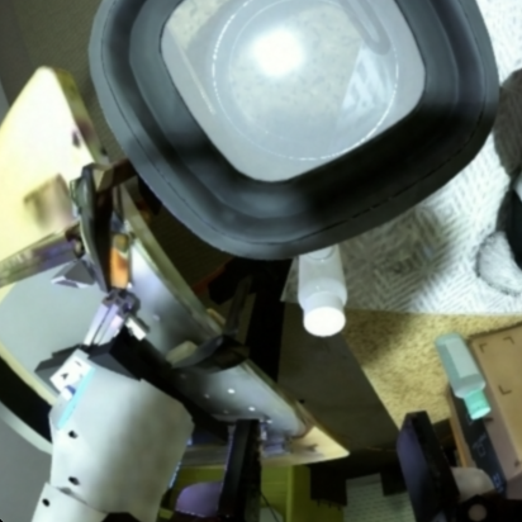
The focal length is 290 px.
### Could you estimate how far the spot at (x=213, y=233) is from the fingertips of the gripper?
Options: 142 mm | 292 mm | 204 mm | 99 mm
99 mm

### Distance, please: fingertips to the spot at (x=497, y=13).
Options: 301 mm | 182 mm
301 mm

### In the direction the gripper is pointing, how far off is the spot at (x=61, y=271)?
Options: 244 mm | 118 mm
118 mm

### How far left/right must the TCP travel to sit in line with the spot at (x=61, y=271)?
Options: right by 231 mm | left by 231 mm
left by 231 mm

